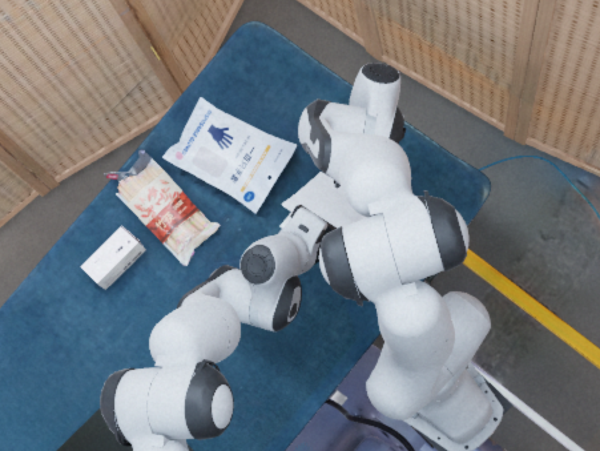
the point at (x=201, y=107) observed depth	2.3 m
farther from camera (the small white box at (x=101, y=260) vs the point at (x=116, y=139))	The point at (x=116, y=139)
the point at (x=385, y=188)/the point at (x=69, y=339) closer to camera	The point at (x=385, y=188)
